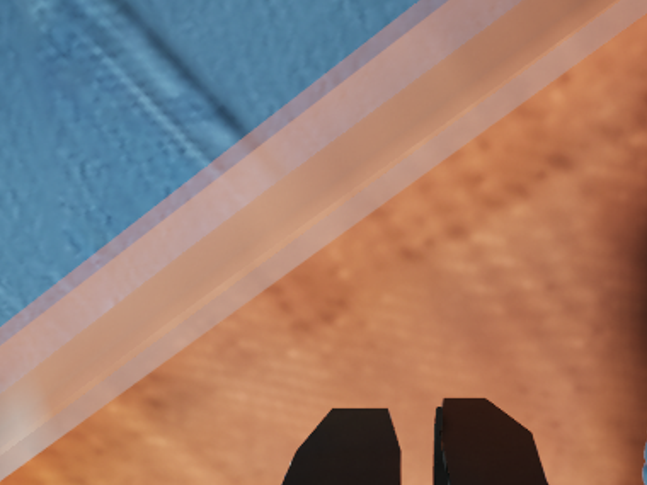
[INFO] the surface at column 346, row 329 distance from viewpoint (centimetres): 16.4
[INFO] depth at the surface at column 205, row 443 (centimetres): 17.8
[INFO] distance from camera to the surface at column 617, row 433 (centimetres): 17.1
